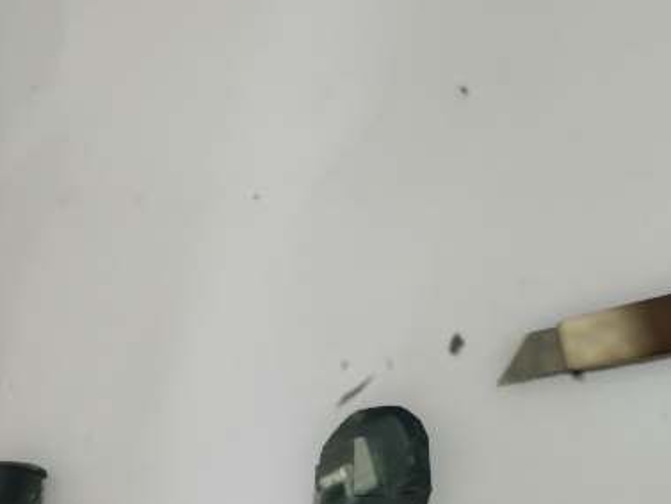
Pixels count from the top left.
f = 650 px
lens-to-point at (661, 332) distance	20 cm
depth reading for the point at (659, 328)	20 cm
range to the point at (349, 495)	19 cm
